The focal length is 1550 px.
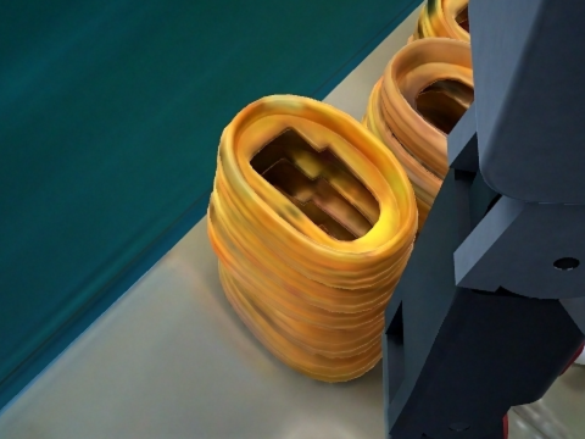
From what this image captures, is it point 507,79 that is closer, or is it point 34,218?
point 507,79

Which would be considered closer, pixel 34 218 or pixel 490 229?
pixel 490 229

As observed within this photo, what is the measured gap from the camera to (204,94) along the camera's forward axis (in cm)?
75.6

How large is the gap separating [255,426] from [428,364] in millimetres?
281

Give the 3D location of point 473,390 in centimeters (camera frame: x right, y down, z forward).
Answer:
(4.8, 4.5, 40.8)

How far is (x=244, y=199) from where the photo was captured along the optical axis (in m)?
0.618

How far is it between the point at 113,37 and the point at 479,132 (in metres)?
0.478

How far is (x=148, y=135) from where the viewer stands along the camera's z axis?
2.432ft

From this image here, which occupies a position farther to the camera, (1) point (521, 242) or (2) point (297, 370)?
(2) point (297, 370)

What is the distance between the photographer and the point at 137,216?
719 mm

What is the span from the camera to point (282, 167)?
0.671m

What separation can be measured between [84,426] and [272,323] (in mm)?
91

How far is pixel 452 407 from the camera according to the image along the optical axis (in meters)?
0.418

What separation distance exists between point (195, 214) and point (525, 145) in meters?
0.429

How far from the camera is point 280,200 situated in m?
0.622

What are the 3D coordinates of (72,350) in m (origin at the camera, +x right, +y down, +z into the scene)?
(-0.096, 0.057, 0.678)

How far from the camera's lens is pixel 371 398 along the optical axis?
0.680m

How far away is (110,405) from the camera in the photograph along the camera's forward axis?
667mm

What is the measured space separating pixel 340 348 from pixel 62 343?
0.124 meters

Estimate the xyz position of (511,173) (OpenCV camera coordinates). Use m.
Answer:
(0.044, -0.009, 0.312)

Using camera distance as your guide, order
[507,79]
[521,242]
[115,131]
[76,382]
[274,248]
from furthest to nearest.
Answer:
[115,131] → [76,382] → [274,248] → [521,242] → [507,79]

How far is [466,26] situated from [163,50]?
0.149m

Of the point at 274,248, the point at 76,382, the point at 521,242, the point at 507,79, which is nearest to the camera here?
the point at 507,79
